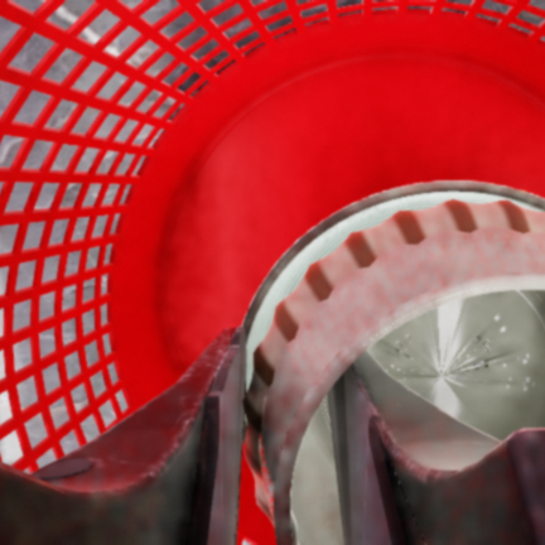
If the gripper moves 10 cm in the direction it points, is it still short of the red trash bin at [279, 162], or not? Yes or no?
no
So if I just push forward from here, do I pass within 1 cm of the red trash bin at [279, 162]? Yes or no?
no
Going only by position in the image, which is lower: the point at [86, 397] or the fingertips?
the point at [86, 397]
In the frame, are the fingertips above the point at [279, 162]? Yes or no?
no
